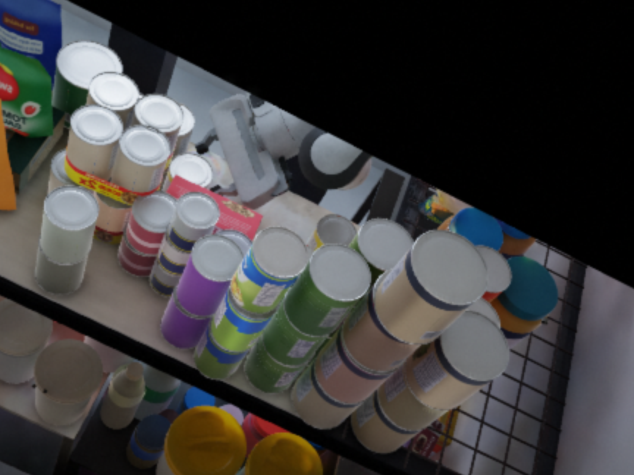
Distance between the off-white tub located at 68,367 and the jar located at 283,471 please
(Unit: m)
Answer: ~0.49 metres
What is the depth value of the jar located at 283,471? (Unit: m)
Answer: ~1.76 metres
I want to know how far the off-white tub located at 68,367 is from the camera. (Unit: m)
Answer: ~1.64 metres
